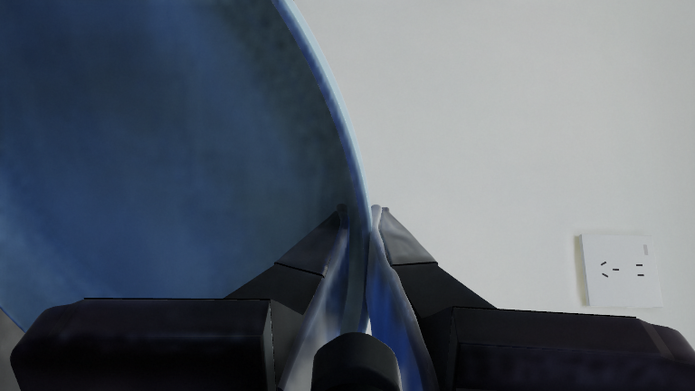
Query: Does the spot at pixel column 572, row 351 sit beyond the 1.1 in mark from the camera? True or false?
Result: true
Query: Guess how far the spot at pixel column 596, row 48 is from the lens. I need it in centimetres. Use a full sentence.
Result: The estimated depth of the spot at pixel column 596, row 48 from the camera is 72.5 cm.
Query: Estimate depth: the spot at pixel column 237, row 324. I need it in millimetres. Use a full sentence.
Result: The z-distance from the camera to the spot at pixel column 237, row 324 is 54 mm.
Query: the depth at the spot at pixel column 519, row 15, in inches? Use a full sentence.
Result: From where the picture was taken, the spot at pixel column 519, row 15 is about 29.2 in away.
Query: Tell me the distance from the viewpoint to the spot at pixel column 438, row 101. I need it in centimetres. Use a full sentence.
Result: The spot at pixel column 438, row 101 appears at a camera distance of 70.2 cm.
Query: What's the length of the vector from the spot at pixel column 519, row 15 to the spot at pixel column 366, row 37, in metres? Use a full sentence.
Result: The real-world distance between the spot at pixel column 519, row 15 and the spot at pixel column 366, row 37 is approximately 0.219 m.
